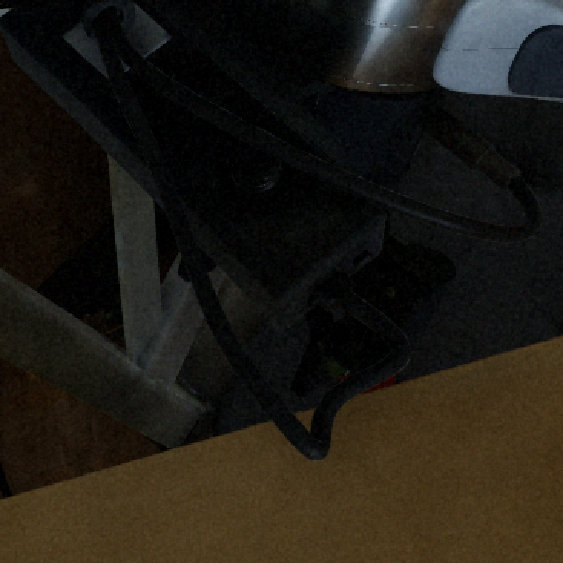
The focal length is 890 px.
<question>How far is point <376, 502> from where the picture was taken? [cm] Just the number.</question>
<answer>26</answer>
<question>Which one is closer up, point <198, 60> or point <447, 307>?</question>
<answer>point <198, 60></answer>
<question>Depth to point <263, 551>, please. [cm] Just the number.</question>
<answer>26</answer>
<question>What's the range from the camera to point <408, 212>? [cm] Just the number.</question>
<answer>24</answer>
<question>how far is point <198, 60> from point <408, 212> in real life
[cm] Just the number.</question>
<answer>8</answer>
